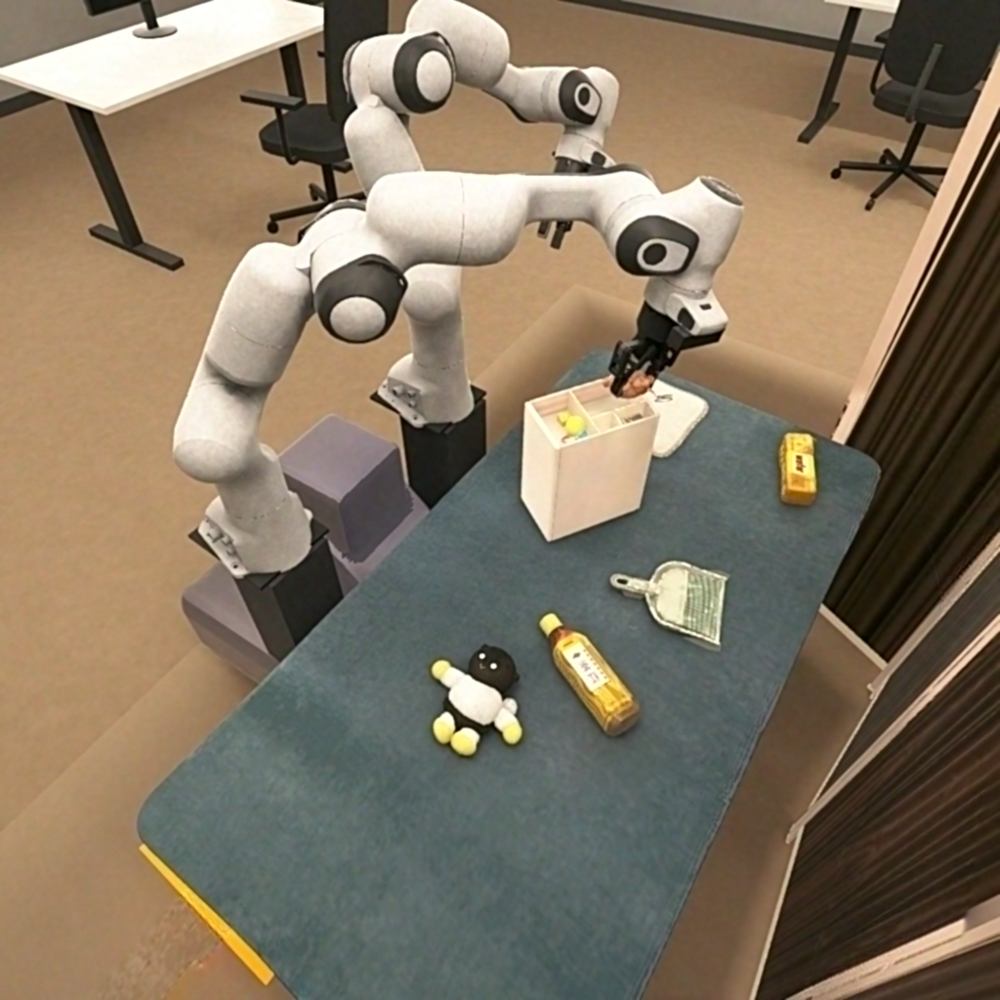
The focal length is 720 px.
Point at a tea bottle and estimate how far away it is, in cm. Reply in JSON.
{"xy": [591, 677], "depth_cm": 111.8}
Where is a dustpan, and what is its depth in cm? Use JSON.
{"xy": [669, 601], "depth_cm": 125.9}
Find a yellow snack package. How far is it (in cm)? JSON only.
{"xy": [793, 493], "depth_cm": 140.7}
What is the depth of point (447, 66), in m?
1.11
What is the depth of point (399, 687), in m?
1.17
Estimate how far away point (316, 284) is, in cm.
89.4
